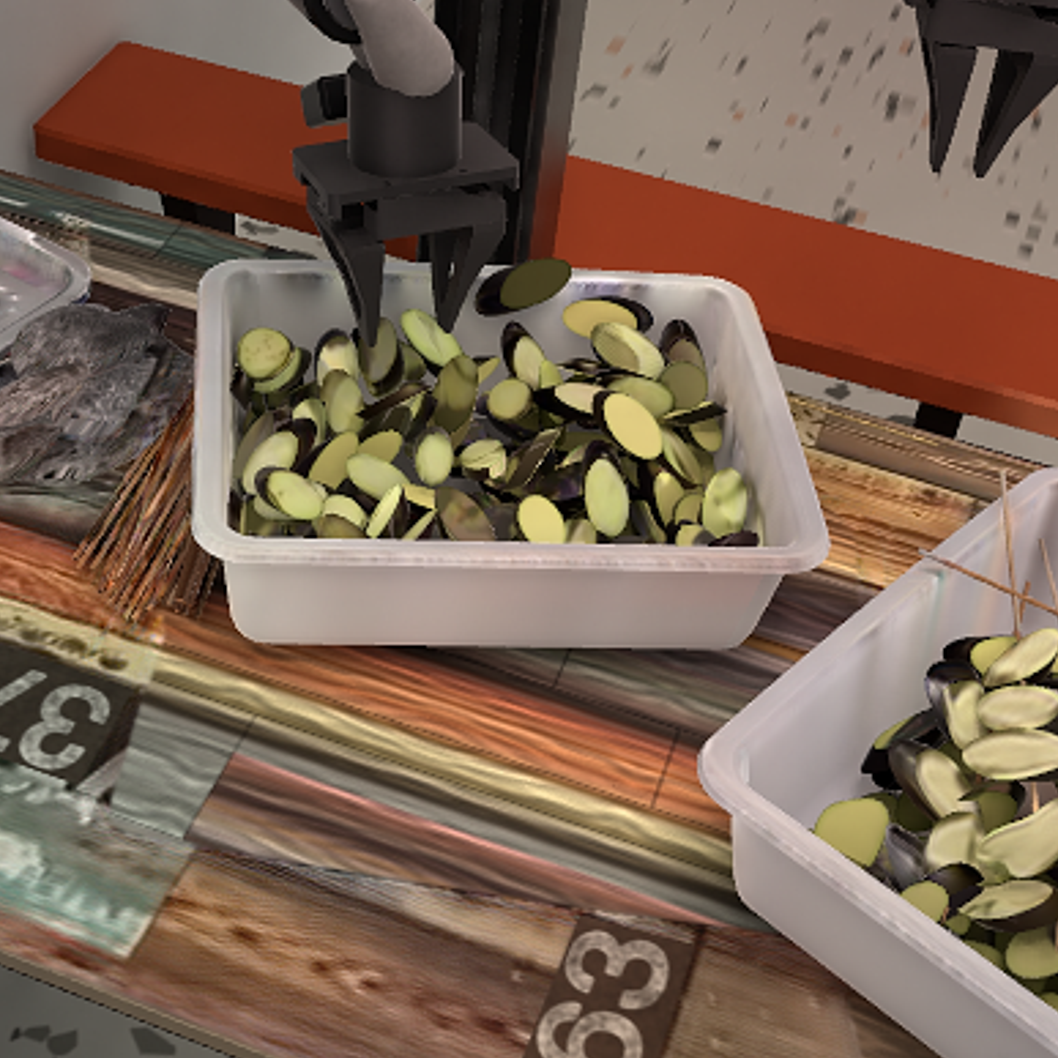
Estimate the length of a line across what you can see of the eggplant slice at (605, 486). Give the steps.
True size ≈ 4.9 cm
Endpoints: (605, 443), (605, 532)
Size in pixels = 532 - 443 = 89 px
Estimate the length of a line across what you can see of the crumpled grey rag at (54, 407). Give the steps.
True size ≈ 9.6 cm
Endpoints: (18, 334), (90, 478)
Size in pixels = √((90 - 18)² + (478 - 334)²) = 161 px
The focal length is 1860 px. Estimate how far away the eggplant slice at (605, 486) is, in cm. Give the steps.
Distance = focal length × true size / size in pixels = 1860 × 4.9 / 89 = 102.4 cm
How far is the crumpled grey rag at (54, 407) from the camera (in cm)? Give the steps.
Distance = focal length × true size / size in pixels = 1860 × 9.6 / 161 = 110.9 cm
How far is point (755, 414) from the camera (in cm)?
101.2
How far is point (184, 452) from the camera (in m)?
1.07
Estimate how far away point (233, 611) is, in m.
0.95
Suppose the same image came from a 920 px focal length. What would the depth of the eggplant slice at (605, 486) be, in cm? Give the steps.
Distance = focal length × true size / size in pixels = 920 × 4.9 / 89 = 50.7 cm
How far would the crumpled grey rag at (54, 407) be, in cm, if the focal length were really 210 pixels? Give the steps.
Distance = focal length × true size / size in pixels = 210 × 9.6 / 161 = 12.5 cm
